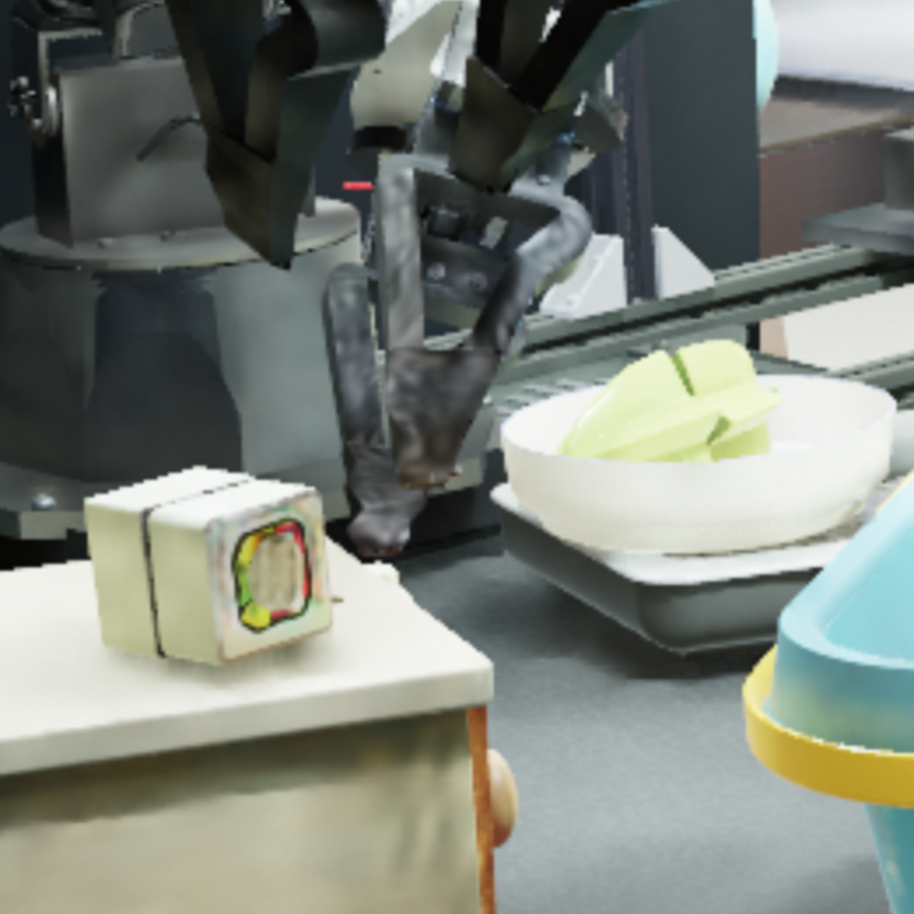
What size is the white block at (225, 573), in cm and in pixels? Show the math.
True span: about 4.2 cm
Edge pixels: (154, 581), (329, 563)
Apparent span = sqrt((329 - 154)^2 + (581 - 563)^2) = 176 px
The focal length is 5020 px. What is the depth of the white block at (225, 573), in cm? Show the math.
Depth = focal length * true span / apparent span = 5020 * 4.2 / 176 = 119.8 cm
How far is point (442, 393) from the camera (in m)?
1.241
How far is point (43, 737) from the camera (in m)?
1.132
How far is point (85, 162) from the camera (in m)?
1.656
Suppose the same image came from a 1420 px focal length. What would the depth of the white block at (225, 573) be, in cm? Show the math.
Depth = focal length * true span / apparent span = 1420 * 4.2 / 176 = 33.9 cm
